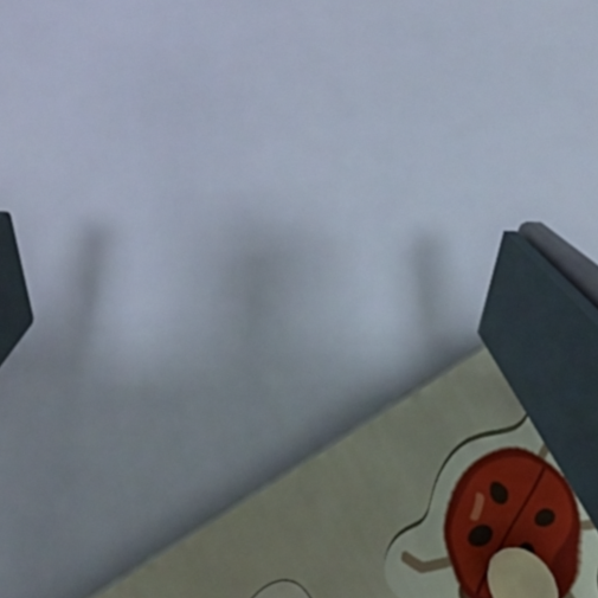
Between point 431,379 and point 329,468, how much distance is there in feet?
0.10

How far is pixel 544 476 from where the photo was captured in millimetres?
119

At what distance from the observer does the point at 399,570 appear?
0.376ft

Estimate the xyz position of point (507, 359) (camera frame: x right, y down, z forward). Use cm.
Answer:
(3.2, 0.8, 7.7)

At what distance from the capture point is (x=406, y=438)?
0.12m

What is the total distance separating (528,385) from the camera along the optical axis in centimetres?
7.2

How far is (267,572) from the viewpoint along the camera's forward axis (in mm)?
112

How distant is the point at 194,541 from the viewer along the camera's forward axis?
0.364ft

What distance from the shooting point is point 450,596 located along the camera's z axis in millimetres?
115

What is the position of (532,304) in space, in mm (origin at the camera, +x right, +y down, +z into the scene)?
(32, 0, 69)

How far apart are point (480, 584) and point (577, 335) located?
0.08 metres

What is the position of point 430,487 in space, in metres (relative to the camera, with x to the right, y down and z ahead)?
(0.029, 0.039, 0.117)

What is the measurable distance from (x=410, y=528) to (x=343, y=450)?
2.1 cm

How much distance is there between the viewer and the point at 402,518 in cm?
11.6

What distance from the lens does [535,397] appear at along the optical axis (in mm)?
70

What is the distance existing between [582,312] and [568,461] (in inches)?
0.73
